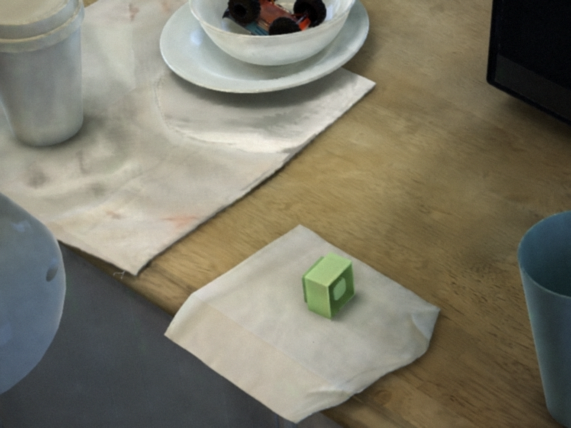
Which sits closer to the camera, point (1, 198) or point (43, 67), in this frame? Point (1, 198).
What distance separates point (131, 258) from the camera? Approx. 1.51m.
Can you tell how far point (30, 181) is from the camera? Approx. 1.59m.
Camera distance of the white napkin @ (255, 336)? Approx. 1.43m.
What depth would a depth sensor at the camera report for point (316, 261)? Approx. 1.44m.
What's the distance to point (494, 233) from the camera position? Approx. 1.50m.
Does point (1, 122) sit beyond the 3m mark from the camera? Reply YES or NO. NO.
